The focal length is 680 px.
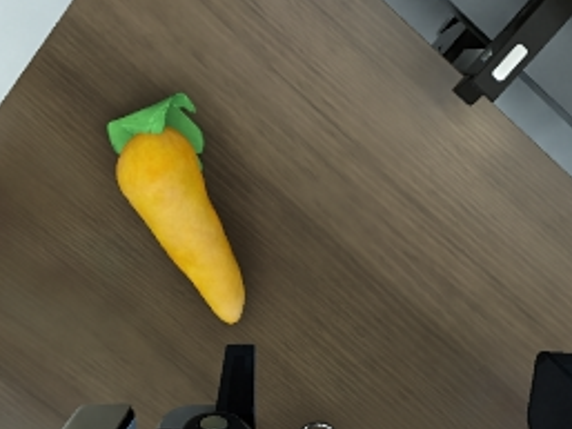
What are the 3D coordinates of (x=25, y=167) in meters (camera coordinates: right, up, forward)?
(-0.145, 0.025, 0.373)

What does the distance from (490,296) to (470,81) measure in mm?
133

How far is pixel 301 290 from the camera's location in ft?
1.282

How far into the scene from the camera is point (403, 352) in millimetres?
400

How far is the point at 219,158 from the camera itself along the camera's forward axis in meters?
0.374

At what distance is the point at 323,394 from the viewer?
40.5 centimetres

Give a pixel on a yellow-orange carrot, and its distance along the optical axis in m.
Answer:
(159,194), 0.337 m

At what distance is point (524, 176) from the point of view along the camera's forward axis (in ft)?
1.243

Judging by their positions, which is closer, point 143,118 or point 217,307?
point 143,118

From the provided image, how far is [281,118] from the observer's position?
370mm

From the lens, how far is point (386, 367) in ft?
1.319

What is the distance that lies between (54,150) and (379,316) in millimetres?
206

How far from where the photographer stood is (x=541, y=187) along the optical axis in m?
0.380

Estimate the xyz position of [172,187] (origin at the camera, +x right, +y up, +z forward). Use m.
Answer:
(-0.057, 0.013, 0.337)

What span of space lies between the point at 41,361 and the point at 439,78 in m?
0.278

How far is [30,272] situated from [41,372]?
6.4 cm
